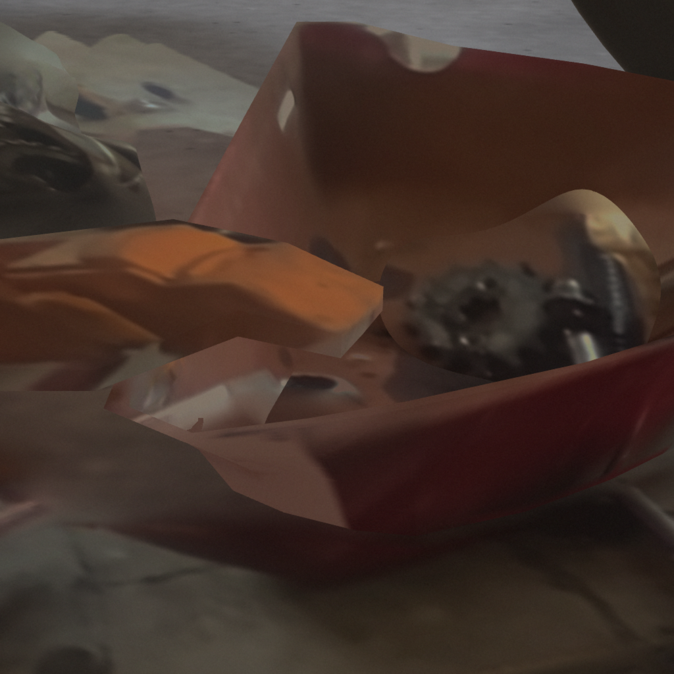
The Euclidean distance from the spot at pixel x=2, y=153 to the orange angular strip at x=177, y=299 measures 12.0 in.
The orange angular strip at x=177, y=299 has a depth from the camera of 17.4 in.
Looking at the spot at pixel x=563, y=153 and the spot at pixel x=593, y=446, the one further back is the spot at pixel x=563, y=153.
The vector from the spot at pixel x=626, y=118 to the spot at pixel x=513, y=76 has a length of 2.1 in.
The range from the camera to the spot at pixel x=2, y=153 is 28.4 in.
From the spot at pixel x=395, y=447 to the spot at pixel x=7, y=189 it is 10.0 in.
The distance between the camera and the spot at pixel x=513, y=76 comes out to 29.6 in.
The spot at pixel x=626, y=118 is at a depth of 29.2 in.
